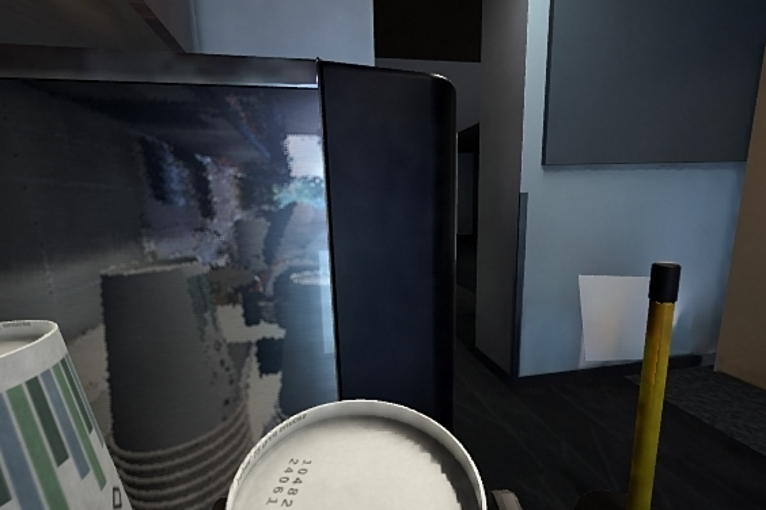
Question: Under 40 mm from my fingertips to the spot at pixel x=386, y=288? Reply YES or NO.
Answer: NO

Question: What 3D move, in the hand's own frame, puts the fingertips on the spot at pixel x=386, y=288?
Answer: right by 7 mm; up by 29 mm; forward by 98 mm

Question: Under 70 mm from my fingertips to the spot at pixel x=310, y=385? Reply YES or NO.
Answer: NO

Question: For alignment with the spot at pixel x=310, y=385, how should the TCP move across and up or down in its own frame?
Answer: left by 36 mm; down by 24 mm

